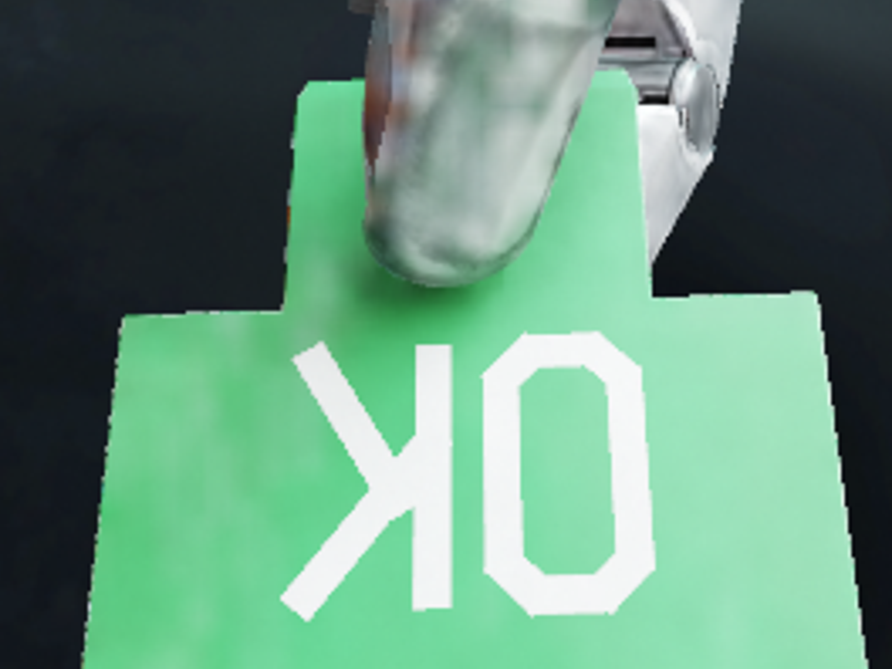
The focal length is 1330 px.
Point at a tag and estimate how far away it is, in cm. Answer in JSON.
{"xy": [532, 522], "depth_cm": 11.3}
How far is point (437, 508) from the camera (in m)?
0.114
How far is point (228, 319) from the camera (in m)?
0.123
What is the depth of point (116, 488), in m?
0.116
